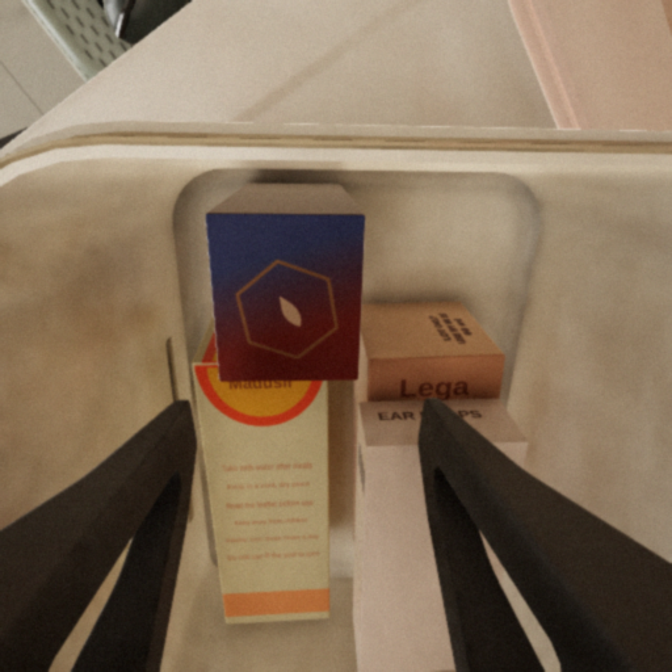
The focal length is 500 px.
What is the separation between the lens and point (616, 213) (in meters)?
0.154

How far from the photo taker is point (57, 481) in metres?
0.123

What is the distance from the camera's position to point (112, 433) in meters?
0.151

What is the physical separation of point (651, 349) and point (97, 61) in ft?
1.709

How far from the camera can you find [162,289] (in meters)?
0.186

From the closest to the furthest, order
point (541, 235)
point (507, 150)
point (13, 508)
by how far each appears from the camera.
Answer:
point (507, 150), point (13, 508), point (541, 235)

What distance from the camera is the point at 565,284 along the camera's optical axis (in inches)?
7.40

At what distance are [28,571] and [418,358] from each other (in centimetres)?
13.0

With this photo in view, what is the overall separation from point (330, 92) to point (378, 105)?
19 millimetres

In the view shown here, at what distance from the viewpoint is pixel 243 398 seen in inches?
6.85

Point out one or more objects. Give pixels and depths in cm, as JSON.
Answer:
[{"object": "pale green carton", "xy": [246, 448], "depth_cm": 18.3}, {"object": "blue red small box", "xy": [257, 251], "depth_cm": 11.7}]

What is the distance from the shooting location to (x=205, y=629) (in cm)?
24.0

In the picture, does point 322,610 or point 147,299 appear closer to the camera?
point 147,299

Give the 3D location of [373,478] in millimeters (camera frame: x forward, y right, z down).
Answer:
(154, 12, 44)

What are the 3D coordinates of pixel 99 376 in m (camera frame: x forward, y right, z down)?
(0.142, -0.067, 0.011)

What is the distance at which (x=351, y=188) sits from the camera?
0.197 m

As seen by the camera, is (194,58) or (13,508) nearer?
(13,508)

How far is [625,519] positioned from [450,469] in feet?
0.356
